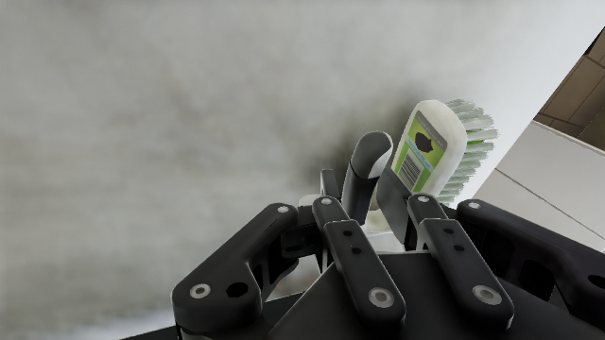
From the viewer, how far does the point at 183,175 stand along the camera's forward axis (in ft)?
0.47

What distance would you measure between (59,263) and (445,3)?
0.749ft

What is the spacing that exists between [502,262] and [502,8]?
0.14 metres

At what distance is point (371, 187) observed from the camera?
0.16 m

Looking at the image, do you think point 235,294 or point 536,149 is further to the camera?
point 536,149

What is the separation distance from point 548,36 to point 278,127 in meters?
0.18

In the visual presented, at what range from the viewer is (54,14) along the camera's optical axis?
9.4 cm

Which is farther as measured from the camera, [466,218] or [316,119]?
[316,119]

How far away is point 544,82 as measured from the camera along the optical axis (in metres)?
0.21

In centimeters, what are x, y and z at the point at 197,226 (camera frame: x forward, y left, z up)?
(16.5, 5.9, -3.1)

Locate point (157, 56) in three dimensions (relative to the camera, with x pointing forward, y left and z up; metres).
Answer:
(0.112, 0.055, 0.043)

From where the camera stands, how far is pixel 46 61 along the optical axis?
100mm

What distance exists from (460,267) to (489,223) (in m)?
0.04

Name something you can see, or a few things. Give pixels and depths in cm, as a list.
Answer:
- white brush (439,150): 15.1 cm

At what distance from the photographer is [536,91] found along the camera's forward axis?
215 millimetres

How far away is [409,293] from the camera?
0.08 m

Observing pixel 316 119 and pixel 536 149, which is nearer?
pixel 316 119

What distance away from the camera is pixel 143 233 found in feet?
0.51
